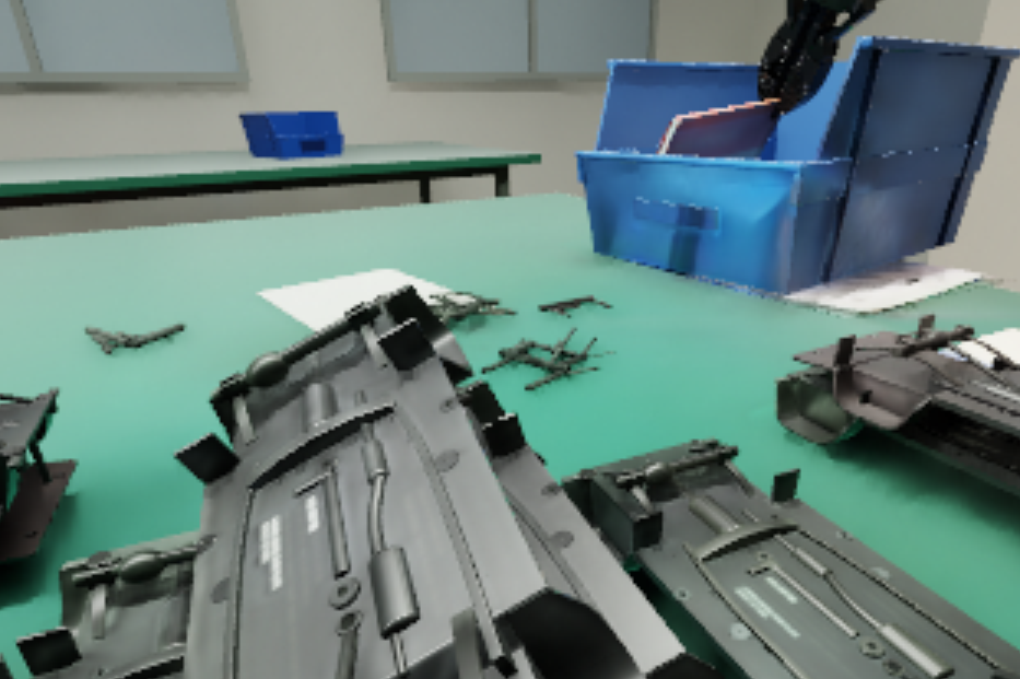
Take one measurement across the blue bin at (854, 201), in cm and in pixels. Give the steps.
Physical size ≈ 41.3 cm
Opposite edges: (584, 188), (986, 150)
Apparent size = sqrt((986 - 584)^2 + (188 - 150)^2) = 404 px
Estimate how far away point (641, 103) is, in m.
0.679
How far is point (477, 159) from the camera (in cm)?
210.2
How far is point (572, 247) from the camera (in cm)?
74.1
